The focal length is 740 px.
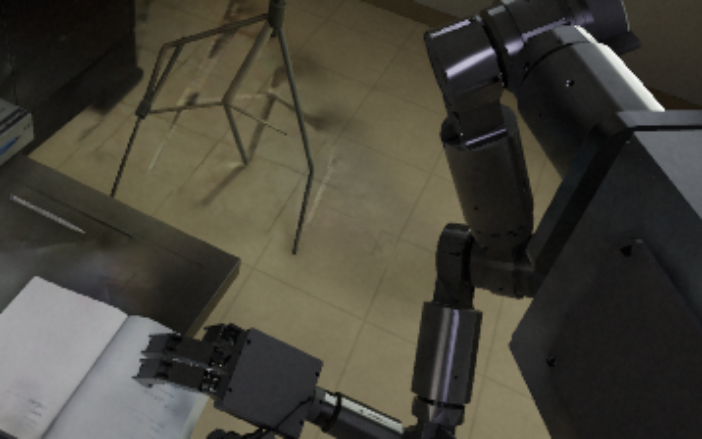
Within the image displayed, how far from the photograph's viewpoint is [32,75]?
195.9 centimetres

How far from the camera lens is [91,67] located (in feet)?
7.304

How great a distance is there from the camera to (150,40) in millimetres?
2622

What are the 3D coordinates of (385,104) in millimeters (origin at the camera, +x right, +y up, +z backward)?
(120, 416, -2628)

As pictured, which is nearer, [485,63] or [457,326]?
[485,63]

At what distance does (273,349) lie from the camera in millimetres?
881

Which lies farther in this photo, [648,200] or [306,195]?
[306,195]

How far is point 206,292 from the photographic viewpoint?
106.8 centimetres

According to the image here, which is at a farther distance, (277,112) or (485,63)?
(277,112)

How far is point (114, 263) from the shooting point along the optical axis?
107.0cm

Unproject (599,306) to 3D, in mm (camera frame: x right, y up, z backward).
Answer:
(156, -54, -482)

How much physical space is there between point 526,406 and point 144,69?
1.632 m

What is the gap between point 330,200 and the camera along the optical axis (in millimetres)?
2238

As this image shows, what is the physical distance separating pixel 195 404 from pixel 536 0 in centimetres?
62.8

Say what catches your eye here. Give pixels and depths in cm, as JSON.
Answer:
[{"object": "tripod", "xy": [275, 6], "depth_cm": 163.1}]

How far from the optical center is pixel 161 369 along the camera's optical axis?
0.853 m

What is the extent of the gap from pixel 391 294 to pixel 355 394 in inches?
13.00

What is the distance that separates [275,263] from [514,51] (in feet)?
4.741
